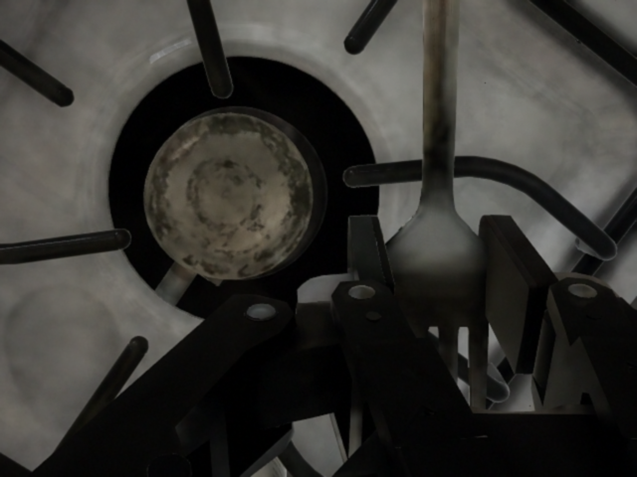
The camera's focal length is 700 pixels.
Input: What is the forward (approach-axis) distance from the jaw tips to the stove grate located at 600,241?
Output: 3.4 centimetres
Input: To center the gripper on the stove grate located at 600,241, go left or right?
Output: Right
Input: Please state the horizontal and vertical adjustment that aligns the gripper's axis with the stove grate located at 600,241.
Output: 6.0 centimetres right / 1.4 centimetres down
